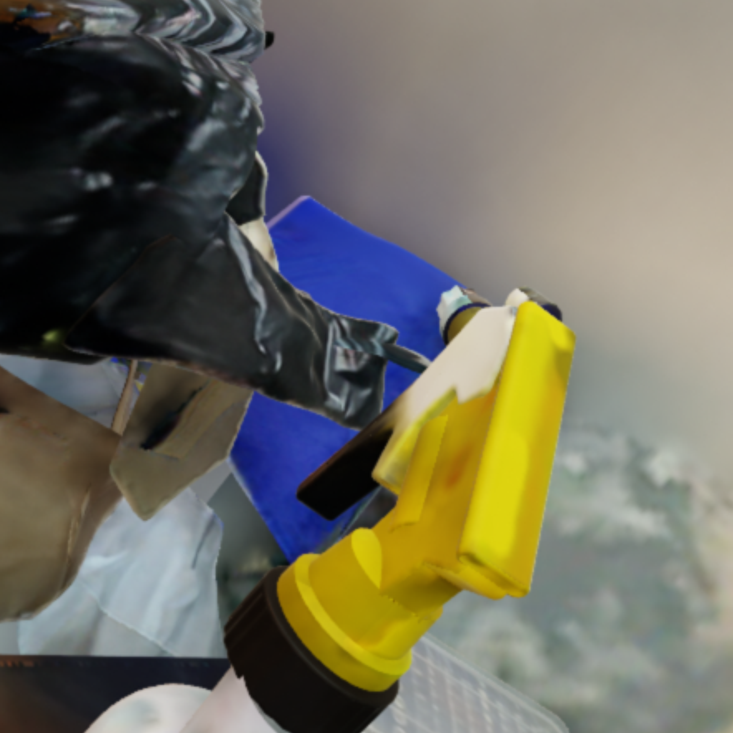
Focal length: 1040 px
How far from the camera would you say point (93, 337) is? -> 37.5 cm.
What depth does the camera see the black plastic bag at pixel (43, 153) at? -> 35.6 cm.
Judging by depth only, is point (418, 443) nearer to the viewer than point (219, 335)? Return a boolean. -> True
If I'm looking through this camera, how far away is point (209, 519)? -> 65.3 cm.
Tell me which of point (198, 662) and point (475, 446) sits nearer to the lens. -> Point (475, 446).
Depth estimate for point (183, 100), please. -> 35.4 cm.
